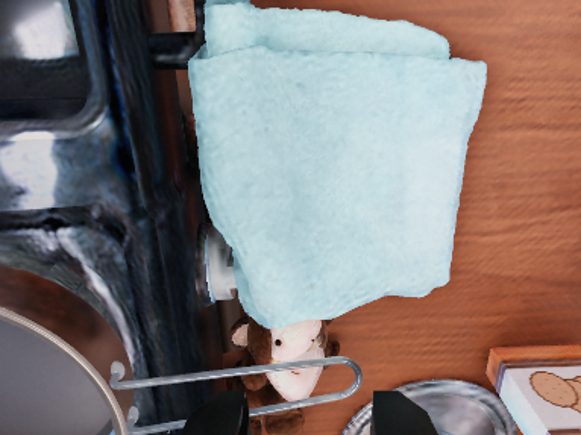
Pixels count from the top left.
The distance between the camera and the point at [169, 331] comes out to 17.5 centimeters.
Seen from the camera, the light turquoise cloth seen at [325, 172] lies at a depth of 17.8 centimeters.
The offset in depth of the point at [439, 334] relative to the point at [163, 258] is 6.8 centimeters.
